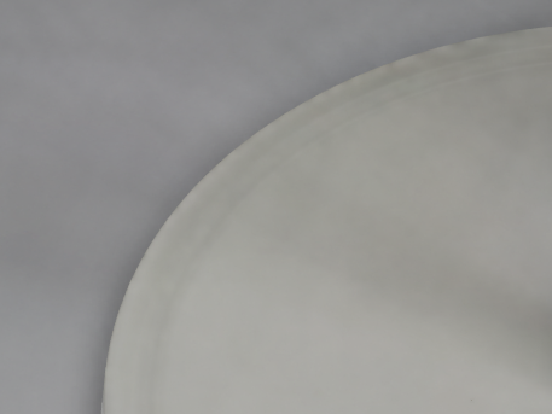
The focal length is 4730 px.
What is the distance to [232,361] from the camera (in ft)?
3.104

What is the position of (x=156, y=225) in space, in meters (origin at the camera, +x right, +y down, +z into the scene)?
(-0.025, 0.004, 0.988)

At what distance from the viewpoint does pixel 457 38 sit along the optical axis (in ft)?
3.364

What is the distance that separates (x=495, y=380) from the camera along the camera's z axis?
941 millimetres

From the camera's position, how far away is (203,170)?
39.34 inches

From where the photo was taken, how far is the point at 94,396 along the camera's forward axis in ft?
3.134

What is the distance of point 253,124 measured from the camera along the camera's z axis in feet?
3.308

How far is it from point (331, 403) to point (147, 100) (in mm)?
106

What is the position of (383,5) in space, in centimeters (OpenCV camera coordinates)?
(2.3, -4.4, 103.3)

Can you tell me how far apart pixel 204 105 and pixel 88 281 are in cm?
5.6

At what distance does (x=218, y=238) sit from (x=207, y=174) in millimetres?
18

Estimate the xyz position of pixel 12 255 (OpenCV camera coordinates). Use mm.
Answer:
(-55, 10, 983)

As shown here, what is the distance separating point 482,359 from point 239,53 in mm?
112

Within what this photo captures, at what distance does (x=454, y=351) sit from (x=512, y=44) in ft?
0.291

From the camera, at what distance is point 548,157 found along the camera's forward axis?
0.984 m

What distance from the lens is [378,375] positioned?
943 mm

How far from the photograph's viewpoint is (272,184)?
98.1 cm
